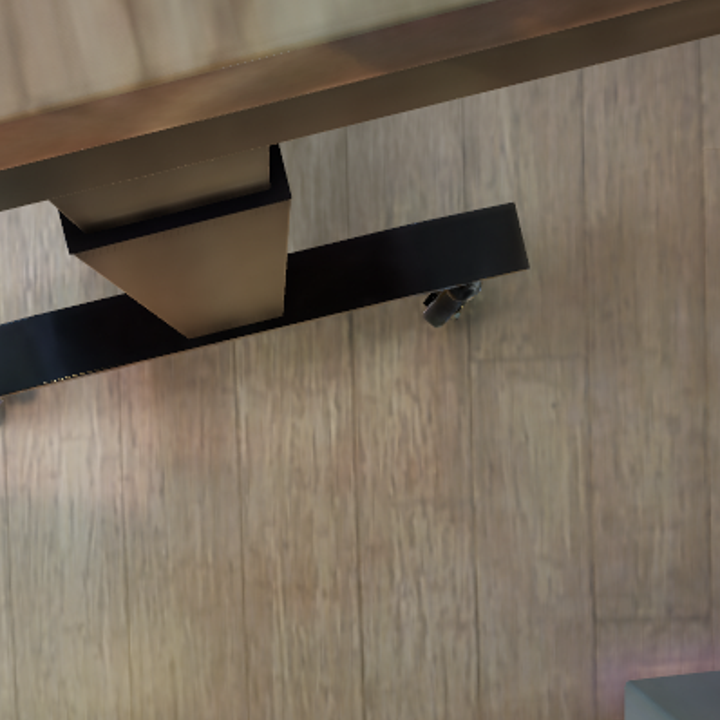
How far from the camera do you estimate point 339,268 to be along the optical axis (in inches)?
34.60

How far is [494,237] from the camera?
910mm

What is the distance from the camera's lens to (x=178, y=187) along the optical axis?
332 mm

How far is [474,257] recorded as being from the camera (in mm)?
903

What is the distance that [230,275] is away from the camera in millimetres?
536

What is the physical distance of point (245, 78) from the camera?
0.633 feet

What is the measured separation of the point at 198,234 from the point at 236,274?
0.140m

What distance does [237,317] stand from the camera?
30.66 inches

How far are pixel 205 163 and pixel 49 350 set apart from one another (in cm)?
59.6

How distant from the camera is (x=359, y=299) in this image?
87.9 centimetres

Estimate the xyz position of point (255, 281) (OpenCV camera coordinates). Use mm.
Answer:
(-72, -53, 587)

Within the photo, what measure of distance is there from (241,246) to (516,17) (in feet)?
0.878

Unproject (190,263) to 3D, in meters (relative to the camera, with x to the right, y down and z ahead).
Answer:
(-0.091, -0.052, 0.459)

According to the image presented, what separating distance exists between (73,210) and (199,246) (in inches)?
4.09

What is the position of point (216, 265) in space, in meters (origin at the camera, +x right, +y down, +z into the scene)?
(-0.082, -0.054, 0.485)

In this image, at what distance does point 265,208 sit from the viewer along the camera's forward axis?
0.380 meters

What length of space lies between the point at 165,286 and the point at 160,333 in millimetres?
356
